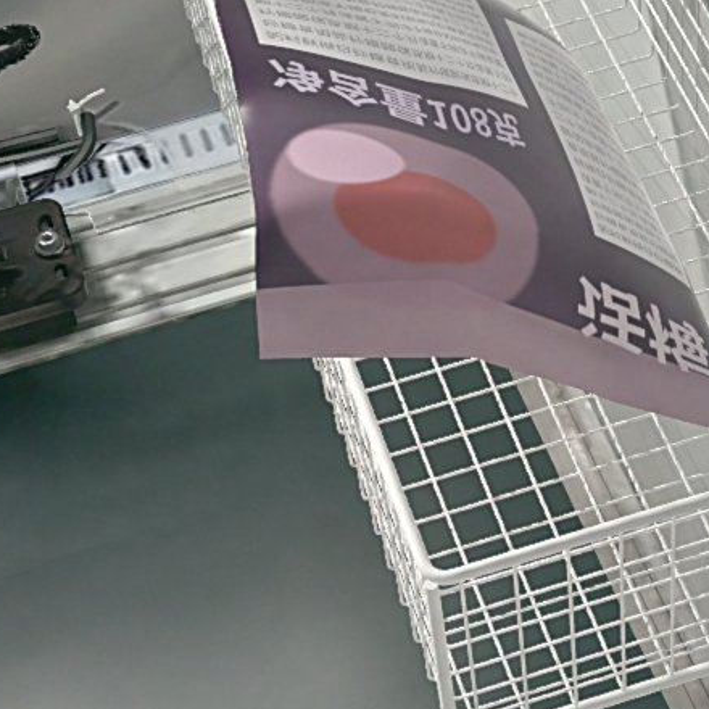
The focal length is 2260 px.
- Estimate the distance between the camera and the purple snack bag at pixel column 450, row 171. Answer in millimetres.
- Roughly 488 mm.
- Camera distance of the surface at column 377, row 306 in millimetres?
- Close to 462 mm.
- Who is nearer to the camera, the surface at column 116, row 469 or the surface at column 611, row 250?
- It looks like the surface at column 611, row 250 is nearer.
